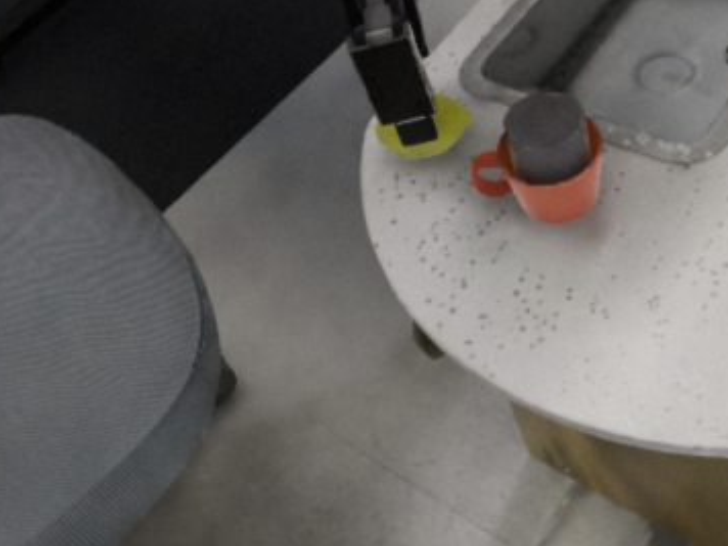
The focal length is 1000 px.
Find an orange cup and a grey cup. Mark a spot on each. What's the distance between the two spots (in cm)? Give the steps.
Orange cup: at (567, 209), depth ≈ 54.5 cm
Grey cup: at (561, 133), depth ≈ 51.6 cm
Gap across the image ≈ 4.0 cm
Depth gap = 54.5 - 51.6 = 2.9 cm
Total distance = sqrt(gap across the image^2 + depth gap^2) = sqrt(4.0^2 + 2.9^2) = 4.9 cm
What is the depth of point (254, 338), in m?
1.254
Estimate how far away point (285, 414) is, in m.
1.174
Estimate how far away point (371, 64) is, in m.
0.487
